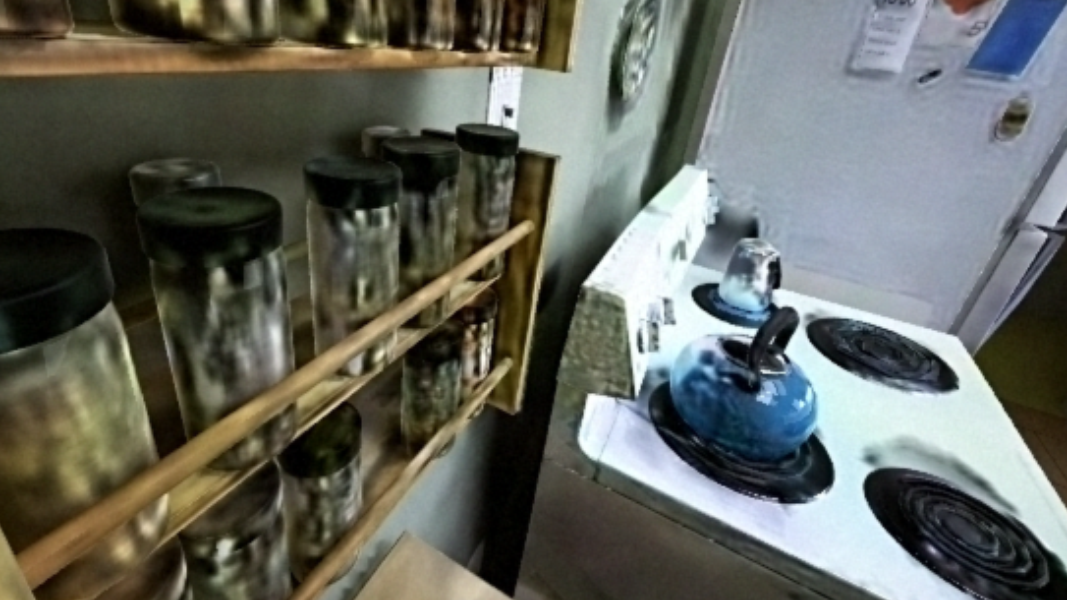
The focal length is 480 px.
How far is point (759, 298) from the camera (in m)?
1.00
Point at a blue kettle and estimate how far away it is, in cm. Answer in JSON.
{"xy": [743, 394], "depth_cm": 61.7}
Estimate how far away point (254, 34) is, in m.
0.13
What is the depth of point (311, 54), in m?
0.16
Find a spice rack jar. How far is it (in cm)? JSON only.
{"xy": [230, 349], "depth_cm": 16.2}
